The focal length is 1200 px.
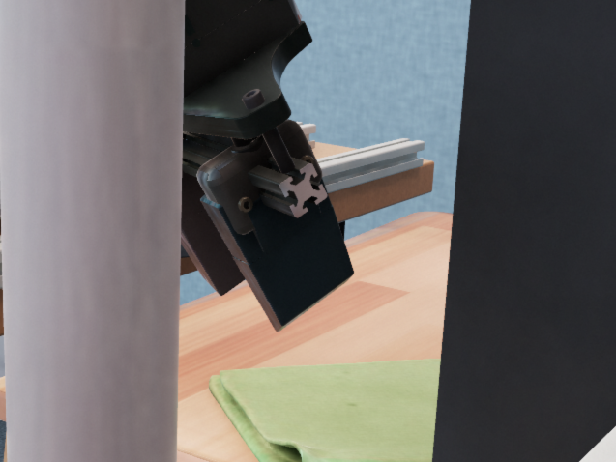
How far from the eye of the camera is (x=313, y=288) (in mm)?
321

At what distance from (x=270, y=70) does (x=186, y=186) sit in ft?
0.20

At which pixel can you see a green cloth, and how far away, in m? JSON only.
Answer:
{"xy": [396, 444], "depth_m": 0.423}

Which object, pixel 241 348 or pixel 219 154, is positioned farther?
pixel 241 348

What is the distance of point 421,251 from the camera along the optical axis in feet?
2.31

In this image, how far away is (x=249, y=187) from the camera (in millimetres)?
300

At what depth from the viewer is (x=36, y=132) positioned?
17.6cm

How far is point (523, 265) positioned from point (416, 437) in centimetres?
11.7

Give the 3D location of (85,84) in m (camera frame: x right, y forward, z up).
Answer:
(-0.032, 0.173, 0.021)

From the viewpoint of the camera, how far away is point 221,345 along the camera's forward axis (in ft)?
1.74

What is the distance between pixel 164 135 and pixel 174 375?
0.132 feet

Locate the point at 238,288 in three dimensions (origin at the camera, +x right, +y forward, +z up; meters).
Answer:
(-0.035, 0.614, -0.029)

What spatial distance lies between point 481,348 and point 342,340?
0.653 ft

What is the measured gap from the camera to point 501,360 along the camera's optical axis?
0.34 metres

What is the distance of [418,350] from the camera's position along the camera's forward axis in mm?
535

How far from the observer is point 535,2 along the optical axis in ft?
1.05

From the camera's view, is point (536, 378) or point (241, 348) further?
point (241, 348)
